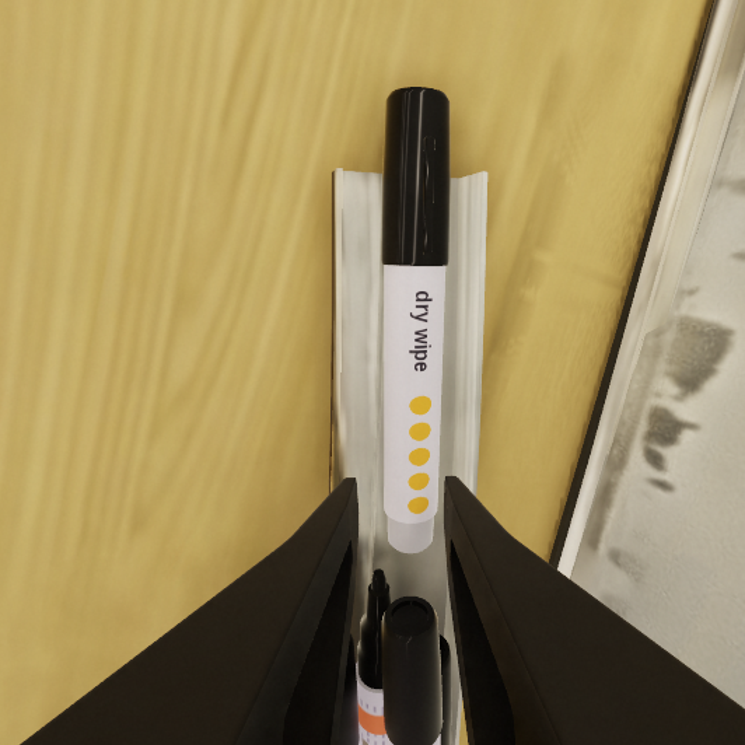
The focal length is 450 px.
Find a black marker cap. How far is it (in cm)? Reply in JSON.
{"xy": [425, 135], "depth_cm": 10.6}
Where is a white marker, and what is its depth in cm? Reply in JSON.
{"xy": [418, 325], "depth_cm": 11.7}
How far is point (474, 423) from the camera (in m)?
0.136
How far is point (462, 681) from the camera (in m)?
0.088
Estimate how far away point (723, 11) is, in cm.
13.9
